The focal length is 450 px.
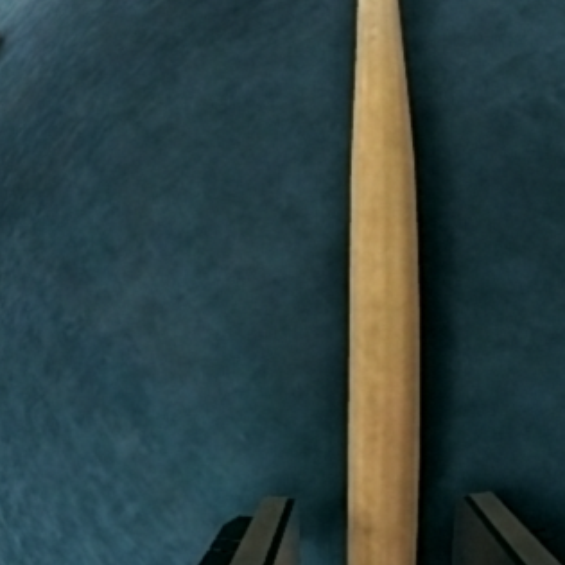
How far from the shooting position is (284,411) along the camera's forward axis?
107mm

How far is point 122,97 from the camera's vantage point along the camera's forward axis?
14.9 centimetres

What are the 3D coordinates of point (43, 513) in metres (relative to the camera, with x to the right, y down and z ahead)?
(-0.083, 0.080, 0.126)

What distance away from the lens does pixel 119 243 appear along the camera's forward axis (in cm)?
13.4

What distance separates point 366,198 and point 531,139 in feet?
0.16

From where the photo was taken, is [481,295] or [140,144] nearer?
[481,295]

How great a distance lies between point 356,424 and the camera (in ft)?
0.29

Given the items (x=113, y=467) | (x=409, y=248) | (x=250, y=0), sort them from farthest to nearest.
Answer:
(x=250, y=0), (x=113, y=467), (x=409, y=248)

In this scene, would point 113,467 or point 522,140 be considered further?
point 113,467

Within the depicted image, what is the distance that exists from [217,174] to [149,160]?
27 millimetres

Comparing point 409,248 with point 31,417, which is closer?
point 409,248

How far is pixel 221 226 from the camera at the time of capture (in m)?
0.12

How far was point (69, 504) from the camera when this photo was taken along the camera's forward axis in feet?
0.40

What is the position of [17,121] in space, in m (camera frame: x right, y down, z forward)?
(-0.124, -0.069, 0.172)

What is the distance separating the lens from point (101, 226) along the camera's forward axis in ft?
0.45

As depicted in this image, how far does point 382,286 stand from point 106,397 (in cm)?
8.8

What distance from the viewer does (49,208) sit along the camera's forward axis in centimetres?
14.9

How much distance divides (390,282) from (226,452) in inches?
2.38

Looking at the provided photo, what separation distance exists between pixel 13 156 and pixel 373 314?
0.17 m

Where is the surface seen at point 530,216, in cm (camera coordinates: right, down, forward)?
(5.9, -1.5, 9.5)

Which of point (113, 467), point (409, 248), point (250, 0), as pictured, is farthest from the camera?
point (250, 0)

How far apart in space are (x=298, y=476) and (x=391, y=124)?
3.40 inches

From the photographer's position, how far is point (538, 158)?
0.10 m
